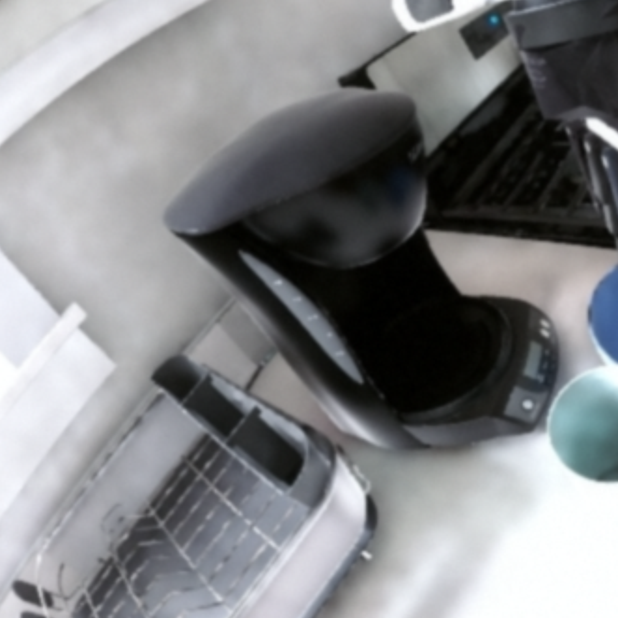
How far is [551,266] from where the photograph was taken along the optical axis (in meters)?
0.536

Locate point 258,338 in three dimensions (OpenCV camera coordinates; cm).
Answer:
(-7.6, 4.4, 71.5)

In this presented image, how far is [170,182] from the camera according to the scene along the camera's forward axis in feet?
2.000

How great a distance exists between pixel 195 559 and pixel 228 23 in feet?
2.285

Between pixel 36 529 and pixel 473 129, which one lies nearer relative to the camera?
pixel 36 529

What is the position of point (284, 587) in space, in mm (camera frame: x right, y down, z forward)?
(-27, 210, 322)

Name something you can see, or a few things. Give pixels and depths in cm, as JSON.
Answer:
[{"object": "dish rack", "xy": [228, 547], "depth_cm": 47.4}, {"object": "black coffee maker", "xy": [348, 195], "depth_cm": 29.9}]

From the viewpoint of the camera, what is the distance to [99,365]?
57.8 centimetres

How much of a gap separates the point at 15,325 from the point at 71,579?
0.372 meters

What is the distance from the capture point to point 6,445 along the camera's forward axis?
0.508 metres

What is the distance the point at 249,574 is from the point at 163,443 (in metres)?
0.206

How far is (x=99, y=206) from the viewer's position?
1.833 ft

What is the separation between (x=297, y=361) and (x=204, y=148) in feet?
1.157

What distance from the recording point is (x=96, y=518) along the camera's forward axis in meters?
0.525

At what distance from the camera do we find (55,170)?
1.689 ft

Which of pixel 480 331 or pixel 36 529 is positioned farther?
pixel 36 529

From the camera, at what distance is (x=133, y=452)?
1.809 ft

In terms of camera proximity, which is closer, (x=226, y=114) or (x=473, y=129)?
(x=226, y=114)
